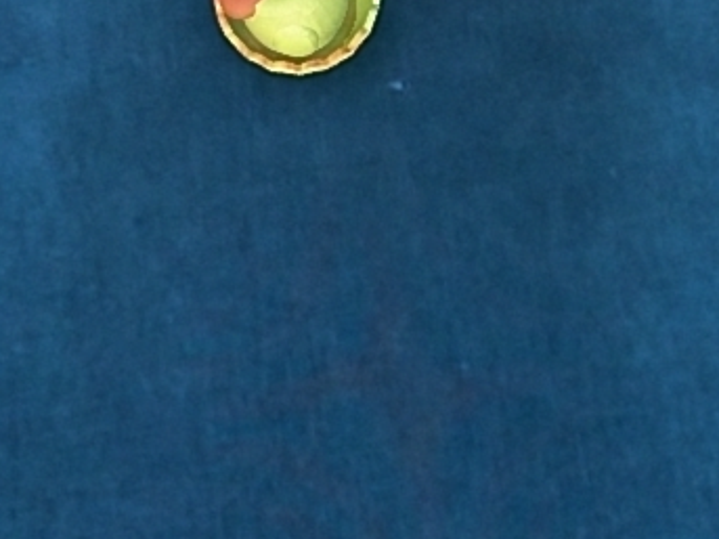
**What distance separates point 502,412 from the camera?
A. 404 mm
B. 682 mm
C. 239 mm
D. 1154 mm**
C.

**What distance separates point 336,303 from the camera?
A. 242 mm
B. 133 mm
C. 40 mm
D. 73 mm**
A.

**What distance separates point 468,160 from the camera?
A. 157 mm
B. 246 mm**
B.

